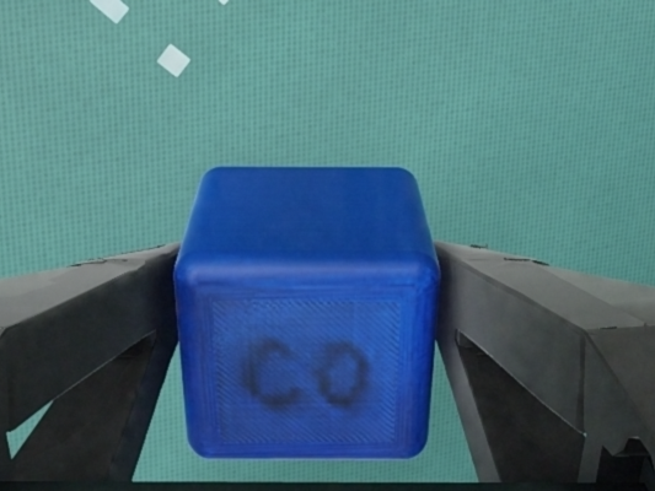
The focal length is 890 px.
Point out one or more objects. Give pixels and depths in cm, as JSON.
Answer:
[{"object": "blue block", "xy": [275, 309], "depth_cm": 13.3}]

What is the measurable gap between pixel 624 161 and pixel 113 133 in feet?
0.49

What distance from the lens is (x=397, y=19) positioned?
0.793 feet

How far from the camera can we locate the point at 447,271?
140 mm

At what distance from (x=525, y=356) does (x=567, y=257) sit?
0.579ft

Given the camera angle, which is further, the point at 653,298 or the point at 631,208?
the point at 631,208

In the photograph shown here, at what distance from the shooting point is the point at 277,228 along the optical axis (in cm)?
14.0

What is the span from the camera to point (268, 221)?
0.468ft

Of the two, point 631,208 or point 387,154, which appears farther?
point 631,208

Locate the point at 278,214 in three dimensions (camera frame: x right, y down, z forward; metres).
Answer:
(-0.008, -0.005, 0.145)

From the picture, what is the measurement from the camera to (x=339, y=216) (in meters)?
0.14

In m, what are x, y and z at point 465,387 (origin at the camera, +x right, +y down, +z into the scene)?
(0.021, 0.022, 0.135)

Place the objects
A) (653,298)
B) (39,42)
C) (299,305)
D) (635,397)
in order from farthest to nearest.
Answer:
(39,42) → (299,305) → (653,298) → (635,397)

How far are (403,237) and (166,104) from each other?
0.12 m

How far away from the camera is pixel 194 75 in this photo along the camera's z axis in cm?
23.3

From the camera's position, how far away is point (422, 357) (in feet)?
0.45

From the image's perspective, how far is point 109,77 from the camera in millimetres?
229
